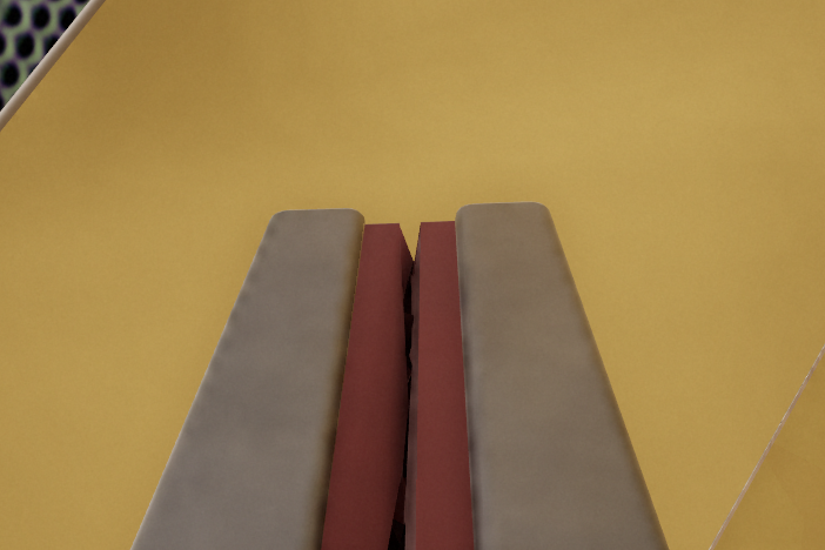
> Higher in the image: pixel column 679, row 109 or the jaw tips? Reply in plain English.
In the image, pixel column 679, row 109 appears higher than the jaw tips.
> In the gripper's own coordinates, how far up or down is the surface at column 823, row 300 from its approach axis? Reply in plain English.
The gripper's vertical error to the surface at column 823, row 300, expressed in its own frame, is 1.2 inches down.
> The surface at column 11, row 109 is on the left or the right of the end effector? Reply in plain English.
In this image, the surface at column 11, row 109 sits on the gripper's left.
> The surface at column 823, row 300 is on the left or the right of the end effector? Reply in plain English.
In this image, the surface at column 823, row 300 sits on the gripper's right.
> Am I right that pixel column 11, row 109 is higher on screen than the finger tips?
Yes.
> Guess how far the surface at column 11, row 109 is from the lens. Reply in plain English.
Seen from the camera, the surface at column 11, row 109 lies at a depth of 4.6 inches.
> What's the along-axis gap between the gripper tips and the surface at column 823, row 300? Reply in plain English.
Along the tool axis, the surface at column 823, row 300 sits beyond the tool tip by 2.7 inches.
